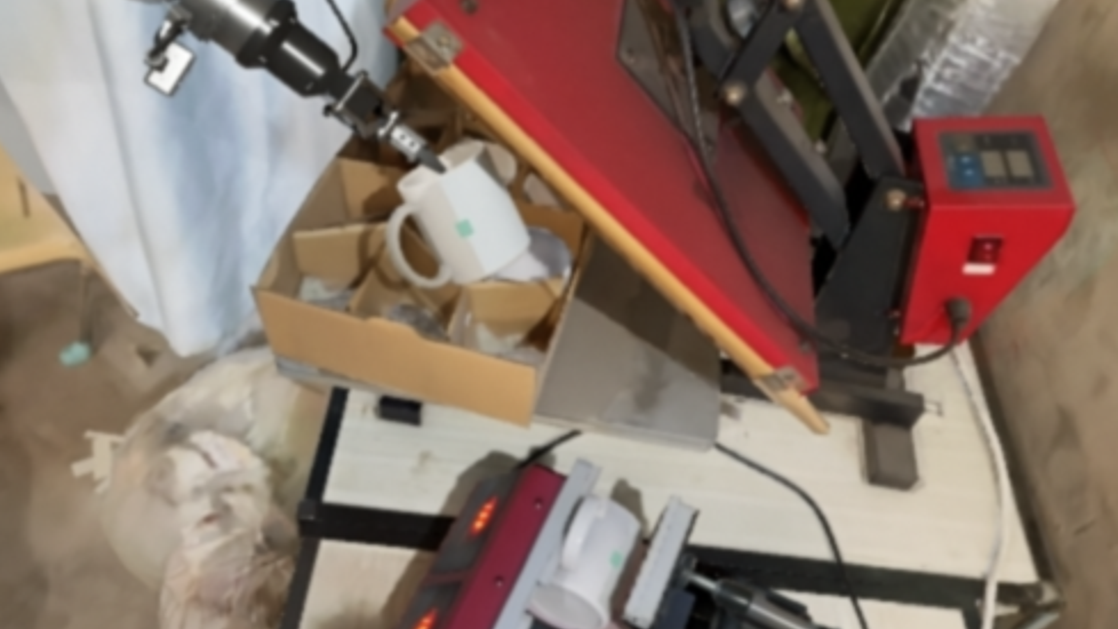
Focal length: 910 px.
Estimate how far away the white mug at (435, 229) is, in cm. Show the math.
Actual size ~ 11.7 cm
Endpoints: (389, 253), (509, 193)
Size in pixels = sqrt((509 - 389)**2 + (253 - 193)**2) = 134 px
Distance from the camera = focal length * actual size / size in pixels = 910 * 11.7 / 134 = 79.5 cm
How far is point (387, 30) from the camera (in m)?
0.584
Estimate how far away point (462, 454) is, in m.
1.012
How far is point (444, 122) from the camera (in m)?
1.041
